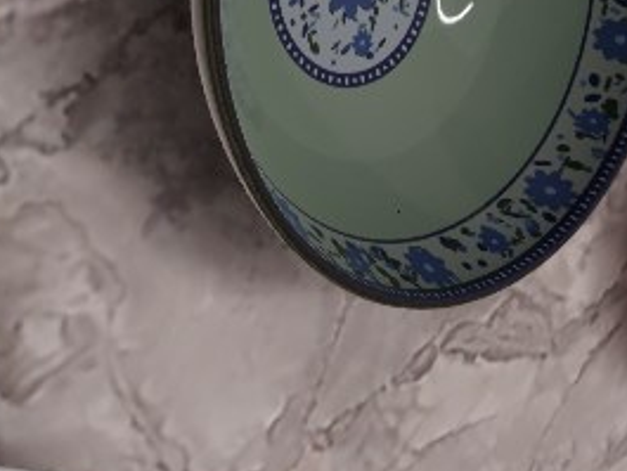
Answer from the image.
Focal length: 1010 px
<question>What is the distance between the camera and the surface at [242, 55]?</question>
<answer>About 236 mm.</answer>
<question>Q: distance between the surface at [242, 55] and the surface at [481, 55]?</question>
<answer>About 83 mm.</answer>
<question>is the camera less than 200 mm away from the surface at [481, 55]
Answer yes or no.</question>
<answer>No.</answer>
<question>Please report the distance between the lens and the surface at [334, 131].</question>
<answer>About 264 mm.</answer>
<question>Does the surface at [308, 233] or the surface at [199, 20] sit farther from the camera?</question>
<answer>The surface at [308, 233].</answer>
